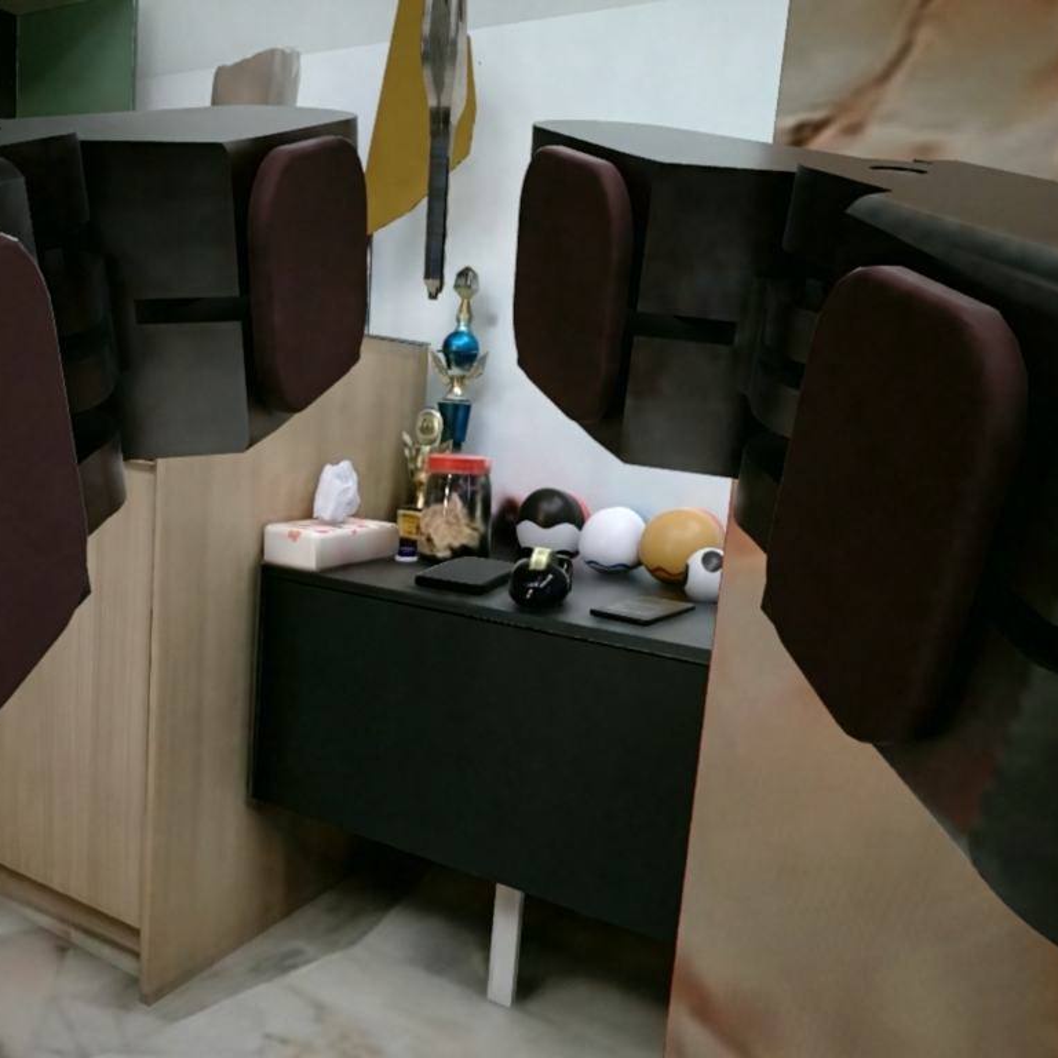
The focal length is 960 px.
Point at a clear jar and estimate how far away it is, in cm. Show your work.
Location: (464, 489)
Edges: (421, 507), (491, 510)
Apparent size = √((491 − 421)² + (510 − 507)²) = 70 px
Real size ≈ 10.6 cm
Distance = focal length × real size ÷ apparent size = 960 × 10.6 ÷ 70 = 145.4 cm
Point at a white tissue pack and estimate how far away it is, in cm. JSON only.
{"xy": [328, 551], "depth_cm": 133.6}
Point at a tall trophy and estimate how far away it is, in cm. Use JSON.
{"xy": [453, 419], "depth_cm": 162.4}
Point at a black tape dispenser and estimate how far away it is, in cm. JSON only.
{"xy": [529, 576], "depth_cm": 119.2}
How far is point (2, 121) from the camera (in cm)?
8.8
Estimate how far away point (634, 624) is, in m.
1.138
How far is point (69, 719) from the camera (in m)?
1.325
